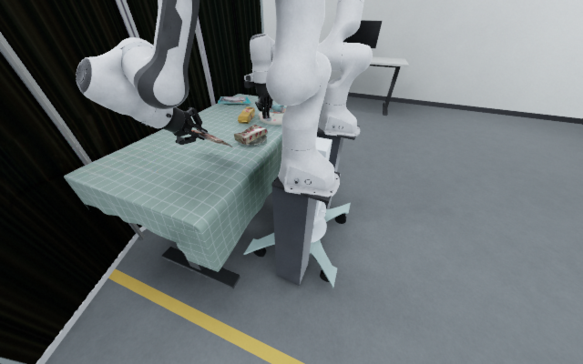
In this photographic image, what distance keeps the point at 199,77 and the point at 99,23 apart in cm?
60.2

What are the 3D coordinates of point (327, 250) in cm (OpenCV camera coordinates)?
(23.0, 44.0, 125.9)

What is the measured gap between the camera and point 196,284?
3.536 feet

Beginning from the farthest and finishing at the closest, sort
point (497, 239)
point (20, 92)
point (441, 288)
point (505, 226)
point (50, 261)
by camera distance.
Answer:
point (505, 226) → point (497, 239) → point (441, 288) → point (50, 261) → point (20, 92)

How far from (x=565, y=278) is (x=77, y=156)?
2.672 m

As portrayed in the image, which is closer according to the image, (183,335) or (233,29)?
(183,335)

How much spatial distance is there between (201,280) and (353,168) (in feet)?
5.257

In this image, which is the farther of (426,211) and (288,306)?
(426,211)

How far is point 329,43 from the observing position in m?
0.839

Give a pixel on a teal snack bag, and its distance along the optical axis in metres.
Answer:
(230, 102), 1.343 metres

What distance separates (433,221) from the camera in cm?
147.0

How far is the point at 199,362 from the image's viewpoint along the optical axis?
0.829m

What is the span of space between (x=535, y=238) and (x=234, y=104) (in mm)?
2278

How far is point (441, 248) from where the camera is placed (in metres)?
1.288

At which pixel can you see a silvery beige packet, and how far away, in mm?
[257, 133], 925 mm

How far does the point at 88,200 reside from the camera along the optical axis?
0.748 meters

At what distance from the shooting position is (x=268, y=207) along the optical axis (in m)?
1.543

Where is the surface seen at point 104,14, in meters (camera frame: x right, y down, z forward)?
(-0.810, -0.728, 0.852)

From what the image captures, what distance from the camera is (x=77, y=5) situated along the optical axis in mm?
780
